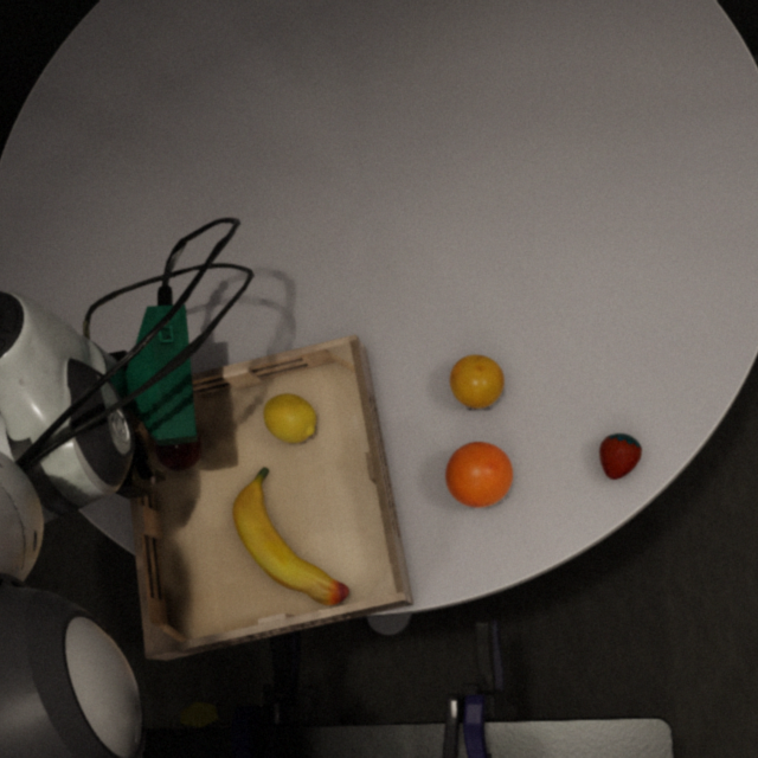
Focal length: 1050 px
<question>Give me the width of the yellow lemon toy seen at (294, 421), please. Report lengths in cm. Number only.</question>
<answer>5.7</answer>
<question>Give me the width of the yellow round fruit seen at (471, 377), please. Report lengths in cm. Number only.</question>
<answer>6.0</answer>
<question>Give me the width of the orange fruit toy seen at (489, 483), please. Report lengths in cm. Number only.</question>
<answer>7.2</answer>
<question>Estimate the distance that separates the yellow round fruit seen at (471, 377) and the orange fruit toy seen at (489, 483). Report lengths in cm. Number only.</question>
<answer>12.0</answer>
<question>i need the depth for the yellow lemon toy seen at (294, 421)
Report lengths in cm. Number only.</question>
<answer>115.8</answer>
